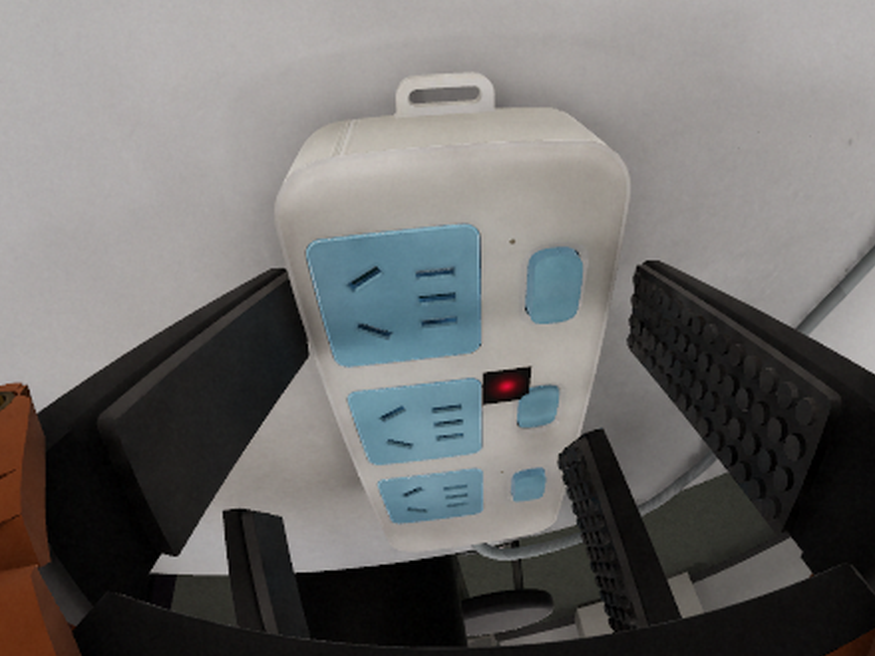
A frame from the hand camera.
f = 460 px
Which way is the spot at pixel column 436, row 613, left or right of the gripper jaws?
Left.
Which way is the spot at pixel column 561, row 430, left or right of the gripper jaws?
Right.
How far forward until the jaws are level with the spot at pixel column 436, row 613, in cm?
10.7 cm.
how far left or right do the fingers have to go to be in line with the spot at pixel column 464, row 641
Answer in cm.
0.8 cm to the left.
Along the approach direction, how far must the gripper still advance to reach the spot at pixel column 561, row 430, in cm?
0.6 cm.
